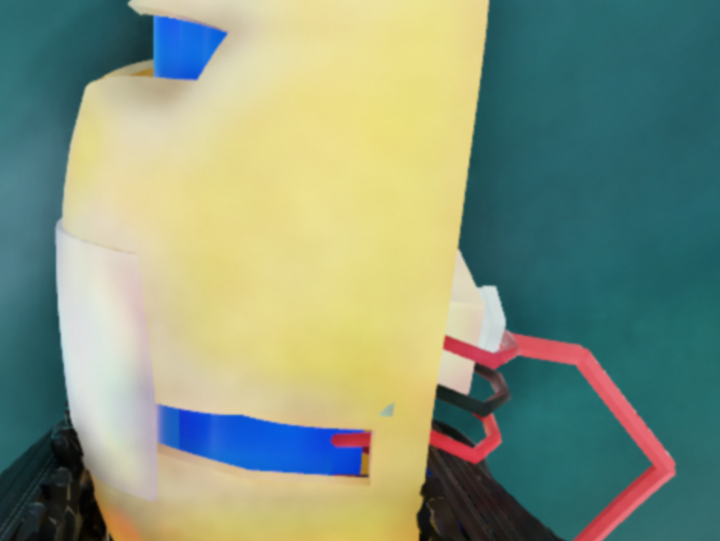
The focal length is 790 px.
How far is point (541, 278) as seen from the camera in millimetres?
106

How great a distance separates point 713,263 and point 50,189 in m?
0.084

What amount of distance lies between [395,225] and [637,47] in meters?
0.048

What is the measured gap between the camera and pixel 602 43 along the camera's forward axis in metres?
0.095

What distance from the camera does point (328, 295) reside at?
0.214 feet

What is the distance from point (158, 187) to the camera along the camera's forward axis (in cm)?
6.4

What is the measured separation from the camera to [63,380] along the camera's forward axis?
101 millimetres

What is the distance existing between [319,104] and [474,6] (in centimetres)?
1.3

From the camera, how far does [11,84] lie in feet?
0.277

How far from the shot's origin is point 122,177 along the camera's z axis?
6.5 centimetres

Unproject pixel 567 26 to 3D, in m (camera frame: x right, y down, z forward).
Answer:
(0.022, -0.027, 0.093)

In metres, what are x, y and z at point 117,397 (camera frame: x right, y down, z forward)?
(-0.023, 0.012, 0.073)

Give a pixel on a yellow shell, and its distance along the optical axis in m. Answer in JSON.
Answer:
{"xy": [205, 344], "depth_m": 0.068}

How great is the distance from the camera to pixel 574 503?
0.406ft
